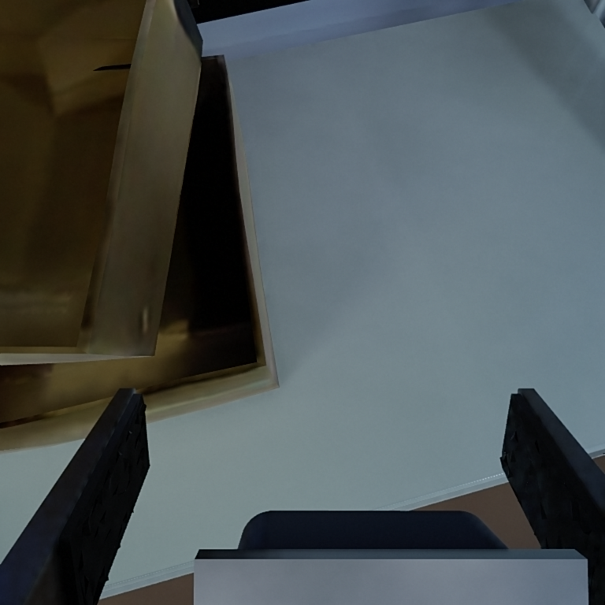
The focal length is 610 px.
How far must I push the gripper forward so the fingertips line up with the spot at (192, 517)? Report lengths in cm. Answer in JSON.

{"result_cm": 19.7}

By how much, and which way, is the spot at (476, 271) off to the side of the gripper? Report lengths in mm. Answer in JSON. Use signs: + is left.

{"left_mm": -130}

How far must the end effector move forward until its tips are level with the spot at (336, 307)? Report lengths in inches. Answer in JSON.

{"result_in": 11.8}

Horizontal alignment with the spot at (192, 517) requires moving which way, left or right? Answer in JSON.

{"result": "left"}

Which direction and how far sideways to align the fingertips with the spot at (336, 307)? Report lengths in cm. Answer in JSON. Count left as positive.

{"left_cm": -2.0}

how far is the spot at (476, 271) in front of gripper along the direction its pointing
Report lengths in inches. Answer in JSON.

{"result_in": 12.6}

